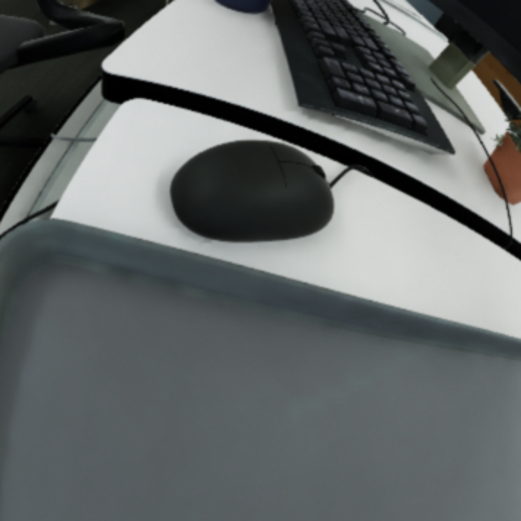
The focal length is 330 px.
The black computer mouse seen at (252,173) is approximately 0.057 m in width.
